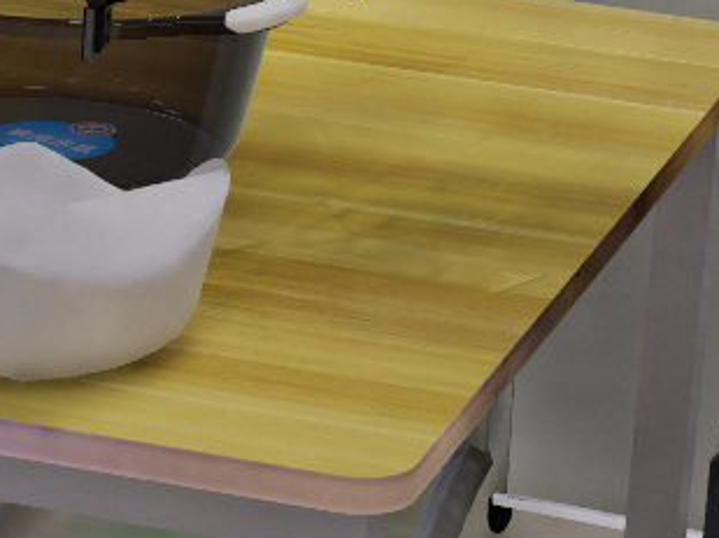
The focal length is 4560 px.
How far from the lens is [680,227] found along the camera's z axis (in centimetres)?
397.8

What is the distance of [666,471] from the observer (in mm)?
4048

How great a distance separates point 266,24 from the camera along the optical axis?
3.338m

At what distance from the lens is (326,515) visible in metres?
2.919

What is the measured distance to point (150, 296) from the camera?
9.887 ft

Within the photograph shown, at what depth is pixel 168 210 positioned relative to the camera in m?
3.048
